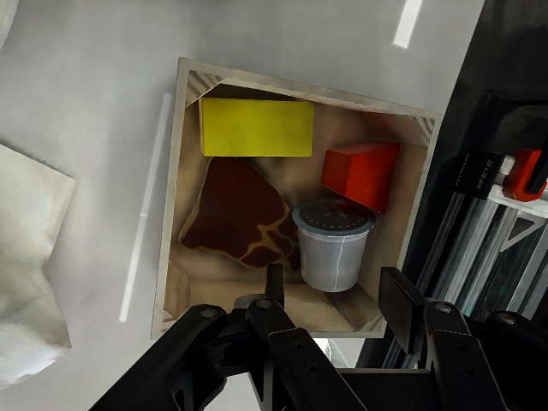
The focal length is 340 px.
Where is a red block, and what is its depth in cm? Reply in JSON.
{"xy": [372, 161], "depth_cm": 19.4}
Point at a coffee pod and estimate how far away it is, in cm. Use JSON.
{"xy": [330, 226], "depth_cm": 19.4}
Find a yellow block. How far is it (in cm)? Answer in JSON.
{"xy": [222, 121], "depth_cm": 17.7}
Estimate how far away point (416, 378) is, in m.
0.09
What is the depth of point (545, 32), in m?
1.22
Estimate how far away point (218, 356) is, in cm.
11.0
